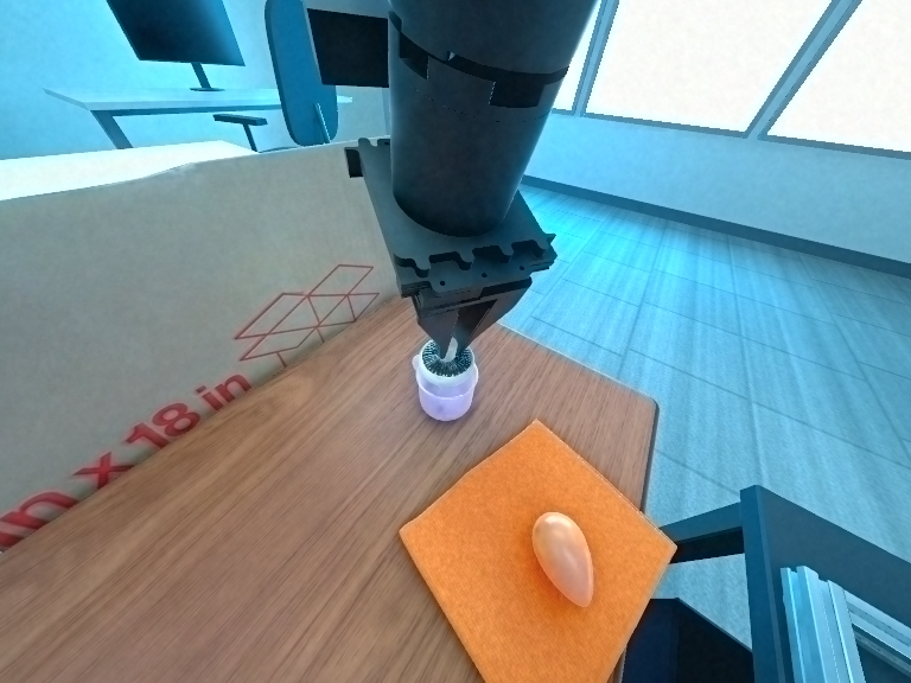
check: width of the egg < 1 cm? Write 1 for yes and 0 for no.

0

